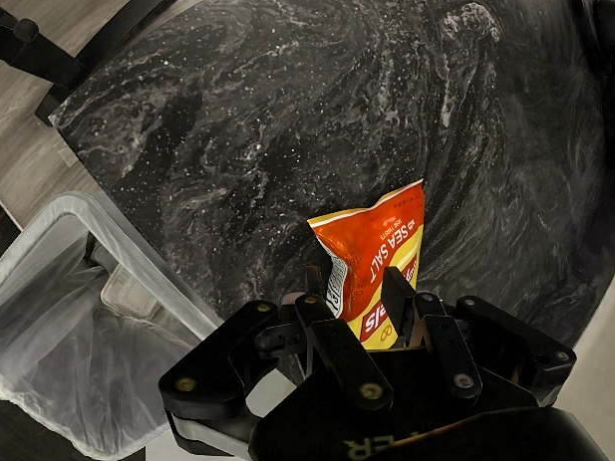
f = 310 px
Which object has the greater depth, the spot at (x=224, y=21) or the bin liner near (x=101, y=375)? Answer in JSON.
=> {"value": "bin liner near (x=101, y=375)"}
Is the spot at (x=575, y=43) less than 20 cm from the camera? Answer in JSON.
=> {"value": false}
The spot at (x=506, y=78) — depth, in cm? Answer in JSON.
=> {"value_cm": 27.0}
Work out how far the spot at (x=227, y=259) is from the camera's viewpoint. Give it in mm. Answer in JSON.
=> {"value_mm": 211}
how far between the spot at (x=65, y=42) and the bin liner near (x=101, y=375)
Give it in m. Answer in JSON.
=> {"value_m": 1.010}
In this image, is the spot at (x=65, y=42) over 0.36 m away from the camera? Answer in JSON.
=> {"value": true}
